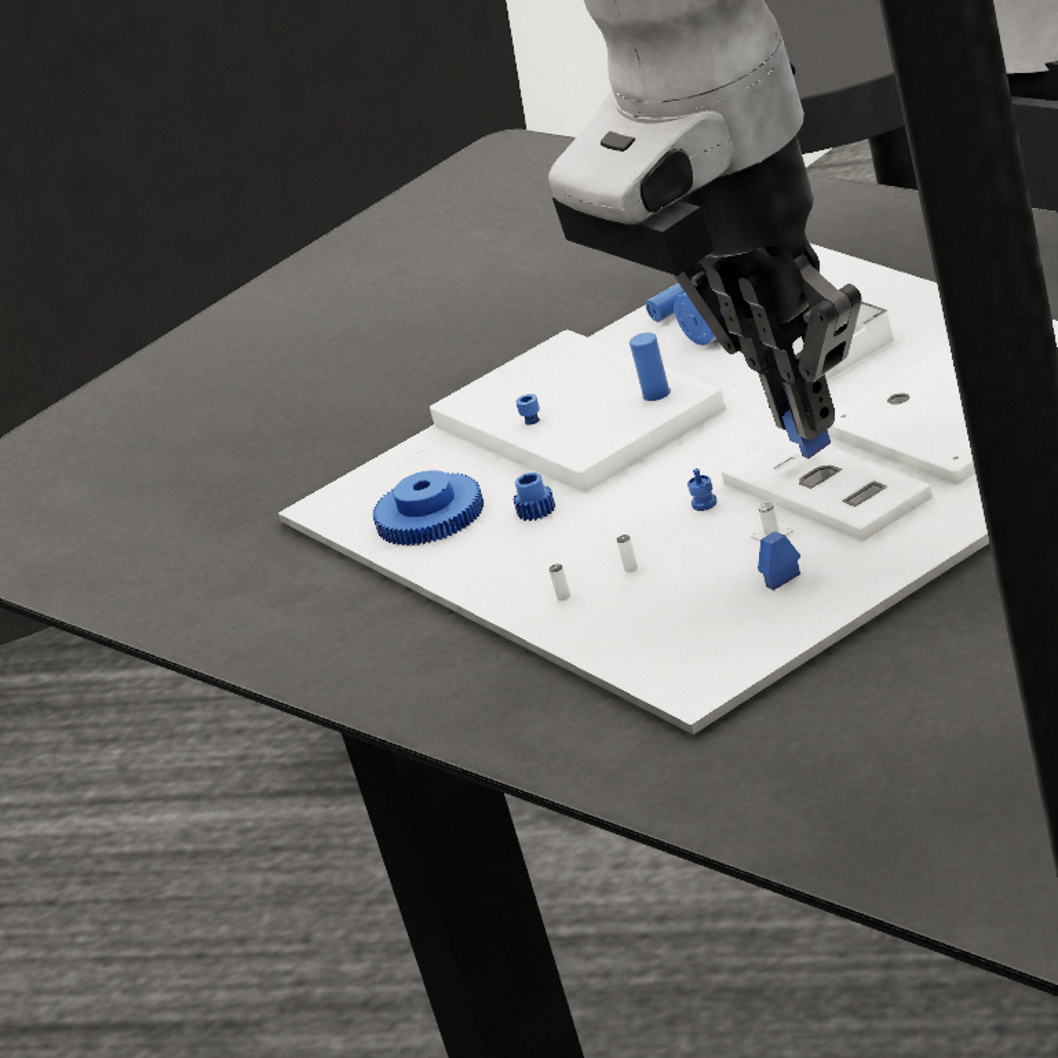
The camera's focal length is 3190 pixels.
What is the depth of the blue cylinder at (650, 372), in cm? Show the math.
Actual span ≈ 4.0 cm
Opposite edges: (641, 333), (658, 400)
Apparent span = √((658 − 641)² + (400 − 333)²) = 69 px
Distance = focal length × actual span ÷ apparent span = 3190 × 4.0 ÷ 69 = 184.9 cm
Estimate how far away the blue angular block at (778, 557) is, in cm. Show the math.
Actual span ≈ 2.2 cm
Opposite edges: (757, 570), (794, 548)
Apparent span = √((794 − 757)² + (570 − 548)²) = 43 px
Distance = focal length × actual span ÷ apparent span = 3190 × 2.2 ÷ 43 = 163.2 cm
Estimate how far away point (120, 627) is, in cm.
178.9
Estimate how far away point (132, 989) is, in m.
2.790
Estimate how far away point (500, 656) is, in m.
1.662
